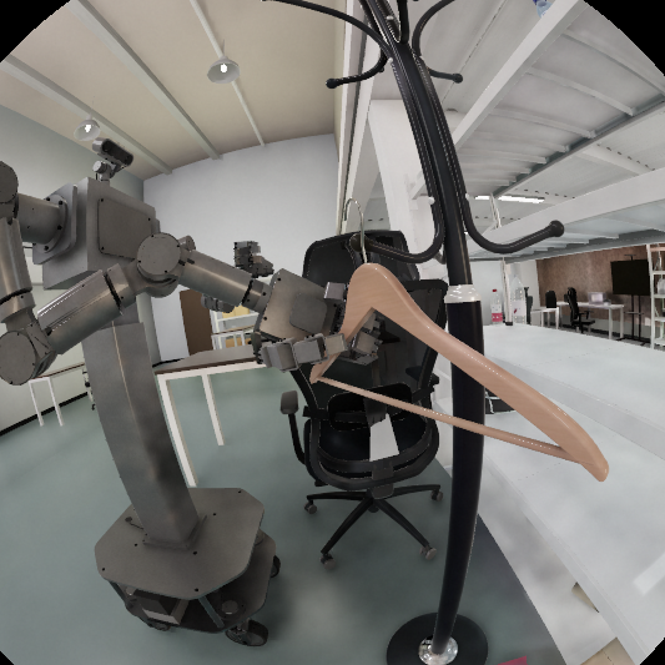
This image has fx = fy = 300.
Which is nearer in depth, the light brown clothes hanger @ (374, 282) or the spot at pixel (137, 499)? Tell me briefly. Closer: the light brown clothes hanger @ (374, 282)
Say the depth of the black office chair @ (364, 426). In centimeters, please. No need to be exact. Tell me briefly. That's 93 cm.
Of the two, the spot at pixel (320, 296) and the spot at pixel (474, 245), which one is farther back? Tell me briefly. The spot at pixel (474, 245) is farther.
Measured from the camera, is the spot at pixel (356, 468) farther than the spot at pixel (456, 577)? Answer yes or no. Yes
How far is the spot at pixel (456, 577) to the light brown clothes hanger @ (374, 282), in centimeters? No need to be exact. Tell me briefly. About 55 cm apart.
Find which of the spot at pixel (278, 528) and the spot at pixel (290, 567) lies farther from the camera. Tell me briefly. The spot at pixel (278, 528) is deeper.
